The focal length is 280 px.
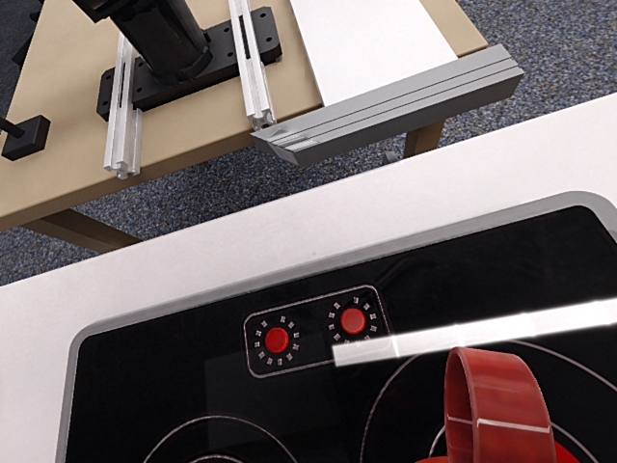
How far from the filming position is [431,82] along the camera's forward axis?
19.6 cm

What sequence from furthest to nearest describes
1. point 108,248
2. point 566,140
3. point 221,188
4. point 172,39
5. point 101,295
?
point 221,188 → point 108,248 → point 172,39 → point 101,295 → point 566,140

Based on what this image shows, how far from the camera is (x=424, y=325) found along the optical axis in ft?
0.39

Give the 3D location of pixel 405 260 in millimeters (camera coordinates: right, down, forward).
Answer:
(46, 14, 131)

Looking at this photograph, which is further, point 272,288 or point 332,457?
point 272,288

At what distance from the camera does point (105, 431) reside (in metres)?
0.13

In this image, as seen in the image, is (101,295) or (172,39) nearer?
(101,295)

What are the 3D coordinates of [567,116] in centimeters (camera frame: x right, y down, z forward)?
(13.3, -5.9, 14.3)

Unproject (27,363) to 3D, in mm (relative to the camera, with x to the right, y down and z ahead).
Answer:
(-164, 77, 163)

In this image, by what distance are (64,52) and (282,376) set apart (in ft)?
1.68

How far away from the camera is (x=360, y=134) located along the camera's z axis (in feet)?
0.66

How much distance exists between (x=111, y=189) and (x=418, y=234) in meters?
0.30

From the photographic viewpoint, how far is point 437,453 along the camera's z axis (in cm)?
10.3

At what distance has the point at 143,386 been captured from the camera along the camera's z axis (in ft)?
0.45

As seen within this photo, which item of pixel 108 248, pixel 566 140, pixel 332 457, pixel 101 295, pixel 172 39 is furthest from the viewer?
pixel 108 248

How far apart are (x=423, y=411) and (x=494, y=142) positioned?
0.13 m

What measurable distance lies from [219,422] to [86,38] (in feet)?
1.66

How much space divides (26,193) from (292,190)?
0.57 meters

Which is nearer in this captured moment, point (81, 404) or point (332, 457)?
point (332, 457)

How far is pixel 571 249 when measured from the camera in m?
0.12

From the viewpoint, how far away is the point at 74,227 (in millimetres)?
356

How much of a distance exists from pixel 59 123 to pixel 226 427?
14.98 inches

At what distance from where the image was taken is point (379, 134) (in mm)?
205
